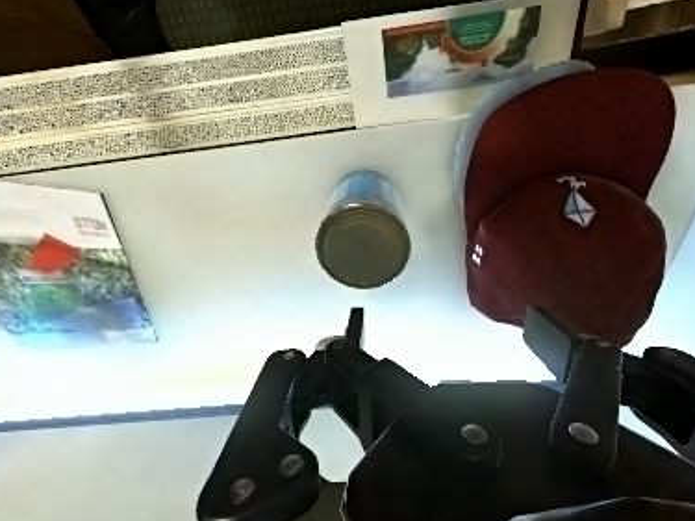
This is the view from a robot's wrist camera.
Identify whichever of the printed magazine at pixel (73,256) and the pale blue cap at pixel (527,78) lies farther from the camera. the printed magazine
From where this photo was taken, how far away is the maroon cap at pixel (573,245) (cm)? 23.4 cm
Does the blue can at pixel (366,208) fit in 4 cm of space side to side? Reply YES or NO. NO
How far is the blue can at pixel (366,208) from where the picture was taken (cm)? 20.3 cm
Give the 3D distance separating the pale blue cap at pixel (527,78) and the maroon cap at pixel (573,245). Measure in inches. 5.7 in
